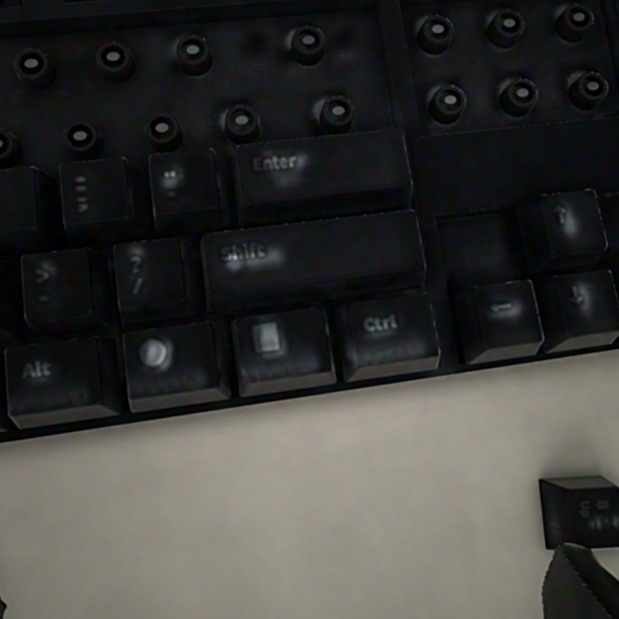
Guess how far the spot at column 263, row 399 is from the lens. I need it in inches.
Somewhere near 5.2 in.

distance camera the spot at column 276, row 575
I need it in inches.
Depth: 5.5 in.

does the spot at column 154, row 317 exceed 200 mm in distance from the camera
no

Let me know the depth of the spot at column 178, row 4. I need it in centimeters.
Estimated at 14.1 cm.

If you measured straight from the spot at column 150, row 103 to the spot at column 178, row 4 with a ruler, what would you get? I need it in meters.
About 0.025 m apart.

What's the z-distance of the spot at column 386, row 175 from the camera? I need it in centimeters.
Maybe 13.1 cm.

